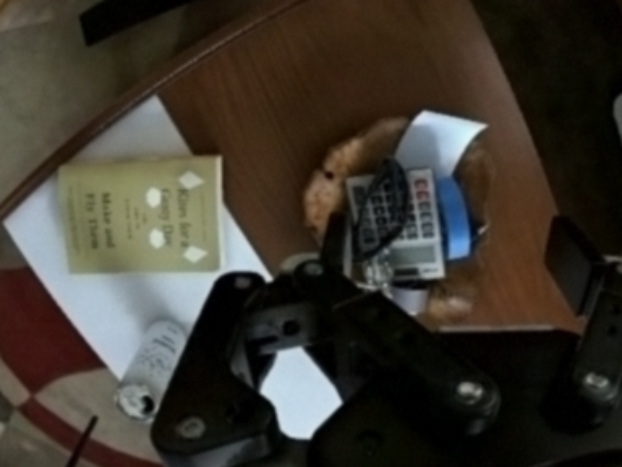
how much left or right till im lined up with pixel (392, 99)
8 millimetres left
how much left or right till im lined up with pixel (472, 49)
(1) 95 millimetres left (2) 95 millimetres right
2
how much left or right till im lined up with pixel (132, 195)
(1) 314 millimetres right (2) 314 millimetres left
2
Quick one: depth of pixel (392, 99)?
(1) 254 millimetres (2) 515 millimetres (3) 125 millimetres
2
